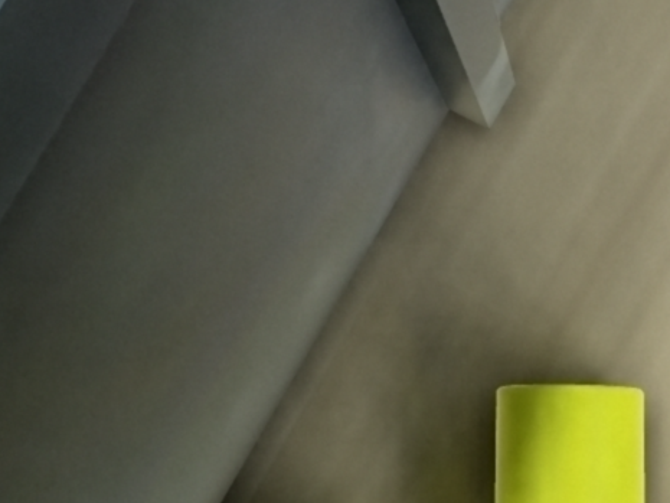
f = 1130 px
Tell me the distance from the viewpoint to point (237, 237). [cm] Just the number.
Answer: 18.1
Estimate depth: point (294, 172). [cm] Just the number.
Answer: 18.9
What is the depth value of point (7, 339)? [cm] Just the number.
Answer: 13.5
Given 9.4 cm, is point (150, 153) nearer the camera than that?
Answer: no
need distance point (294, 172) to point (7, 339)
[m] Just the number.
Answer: 0.067
